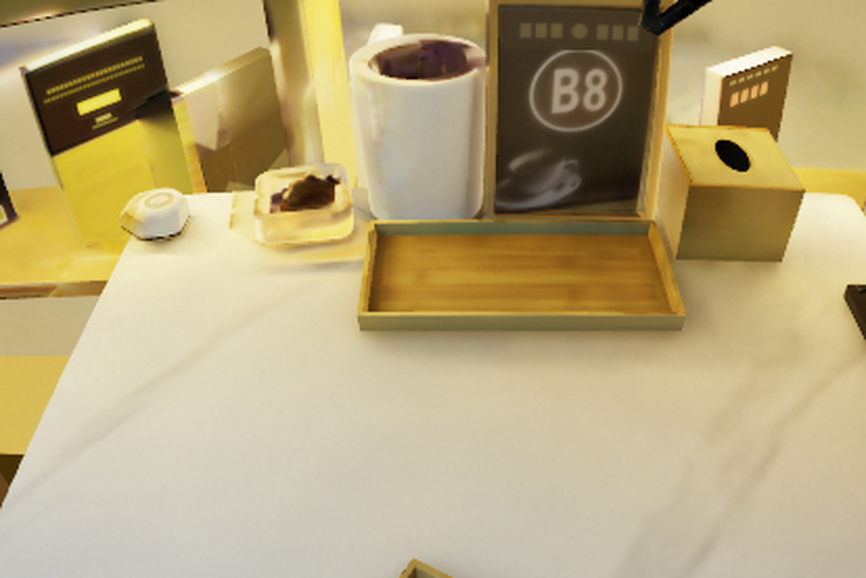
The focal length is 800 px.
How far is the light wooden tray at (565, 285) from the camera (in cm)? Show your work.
Real size ≈ 28.3 cm
Opposite edges: (362, 275), (673, 275)
Size in pixels = 673 - 362 = 311 px
Distance = focal length * real size / size in pixels = 800 * 28.3 / 311 = 72.8 cm
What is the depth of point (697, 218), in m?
0.662
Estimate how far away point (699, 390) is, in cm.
57.8
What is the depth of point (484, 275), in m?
0.703
